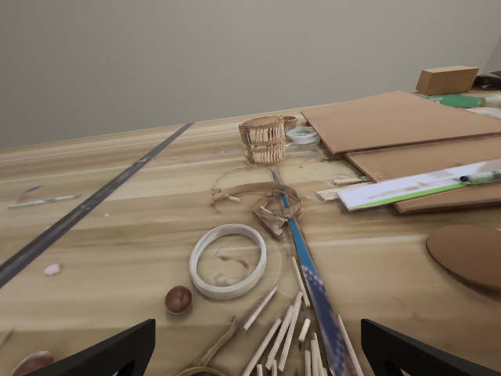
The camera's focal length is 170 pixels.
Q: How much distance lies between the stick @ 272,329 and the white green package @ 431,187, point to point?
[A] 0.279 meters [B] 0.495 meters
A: A
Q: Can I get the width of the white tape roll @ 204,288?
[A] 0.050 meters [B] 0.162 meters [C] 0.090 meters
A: C
